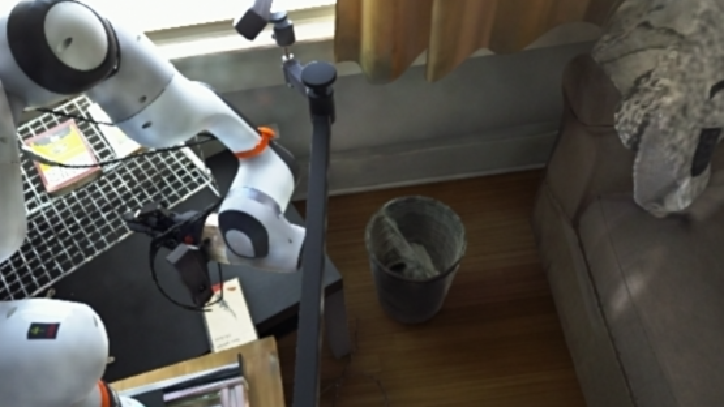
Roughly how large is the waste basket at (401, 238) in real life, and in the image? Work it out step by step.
True size ≈ 38.0 cm
Edges: (384, 310), (433, 199)
Apparent size = √((433 - 384)² + (310 - 199)²) = 121 px
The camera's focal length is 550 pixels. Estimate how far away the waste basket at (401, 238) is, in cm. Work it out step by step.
Depth = focal length · true size / apparent size = 550 · 38.0 / 121 = 172.7 cm
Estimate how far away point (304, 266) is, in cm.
57.5
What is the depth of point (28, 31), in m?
0.525
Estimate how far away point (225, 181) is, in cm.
153.6
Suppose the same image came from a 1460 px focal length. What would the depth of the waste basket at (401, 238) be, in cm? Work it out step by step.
Depth = focal length · true size / apparent size = 1460 · 38.0 / 121 = 458.5 cm
